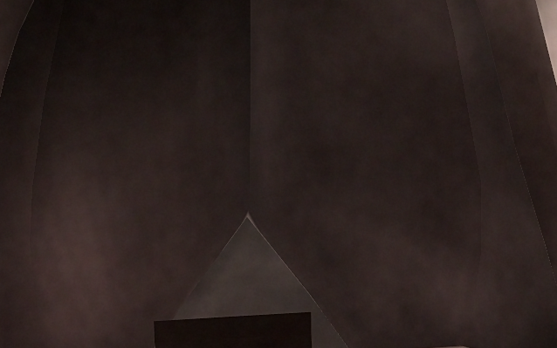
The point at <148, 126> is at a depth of 151 mm.
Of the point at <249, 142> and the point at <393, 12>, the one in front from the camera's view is the point at <393, 12>.
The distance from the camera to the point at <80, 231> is 147 mm.
